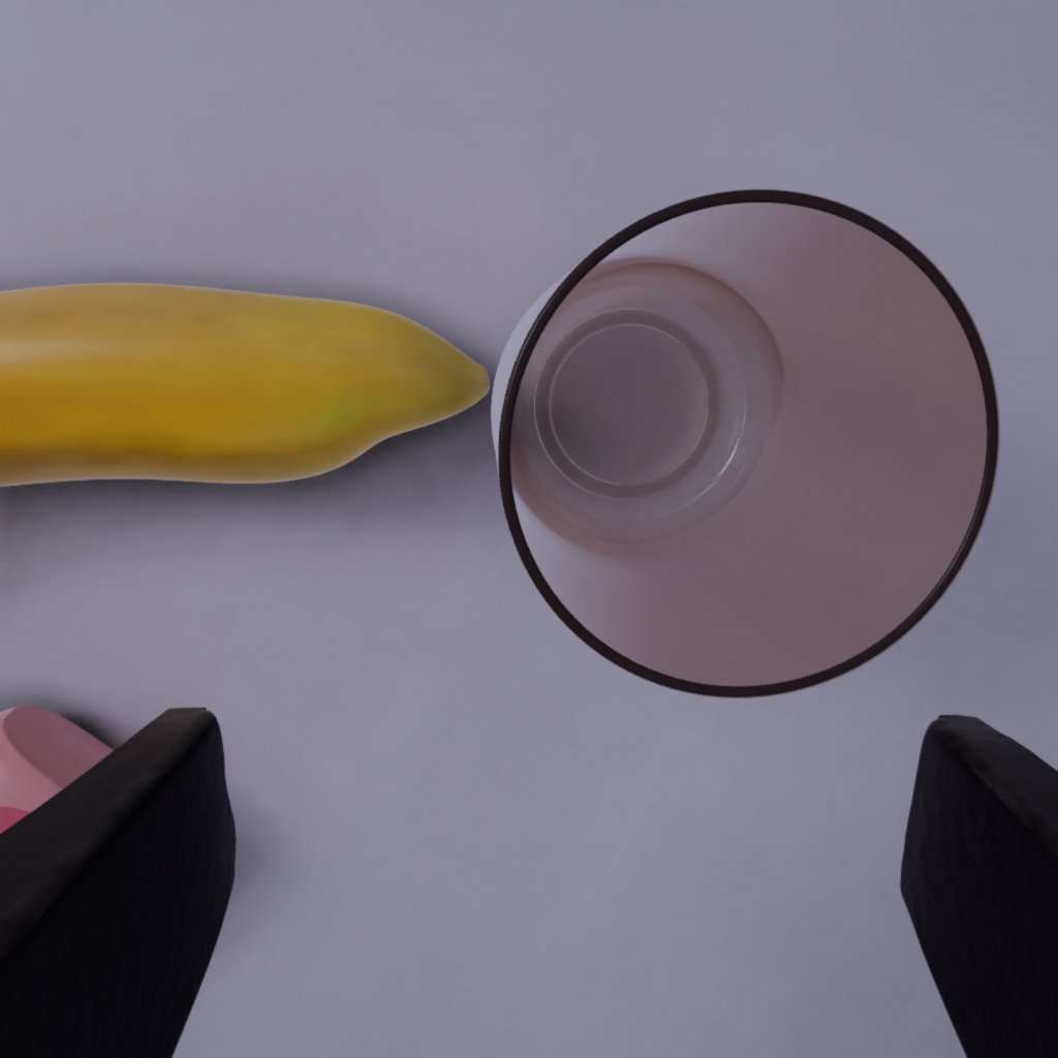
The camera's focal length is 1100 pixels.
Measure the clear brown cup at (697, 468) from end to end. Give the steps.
Real span ~ 7.8 cm
Opposite edges: (520, 557), (977, 329)
Span in the image = sqrt((977 - 520)**2 + (557 - 329)**2) = 511 px
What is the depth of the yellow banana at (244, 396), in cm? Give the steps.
Real span ~ 3.7 cm
Opposite edges: (243, 291), (245, 483)
Span in the image = sqrt((245 - 243)**2 + (483 - 291)**2) = 192 px
Distance = focal length * real span / span in the image = 1100 * 3.7 / 192 = 21.2 cm
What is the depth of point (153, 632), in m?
0.25
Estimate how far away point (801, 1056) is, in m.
0.28
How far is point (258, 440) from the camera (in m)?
0.20
